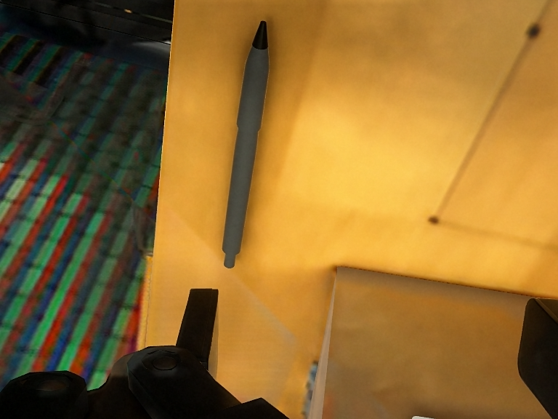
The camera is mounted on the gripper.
Operator: what is distance of the pen at (243, 177) to the camera
A) 6.2 inches
B) 21.7 inches
C) 11.6 inches
D) 3.3 inches
Robot: C)
Operator: At what distance from the camera does pixel (261, 24) appear?
A) 14.7 inches
B) 9.6 inches
Robot: B)
Operator: Find the distance between pixel (37, 322) and the camera.
A) 29.5 inches
B) 55.2 inches
Robot: A)
Operator: Does pixel (444, 382) appear closer to the camera than pixel (22, 398) in this picture?
A) No
B) Yes
Robot: A)
Operator: How much farther off is pixel (71, 269) than pixel (524, 300)?
A) 18.8 inches
B) 10.5 inches
Robot: A)
Operator: Estimate how far from the lens pixel (103, 253) is.
A) 32.9 inches
B) 22.5 inches
C) 48.0 inches
Robot: A)
Operator: Any idea how far the pen at (243, 177) is from pixel (524, 300)?
A) 1.5 inches
B) 3.0 inches
C) 6.3 inches
Robot: C)
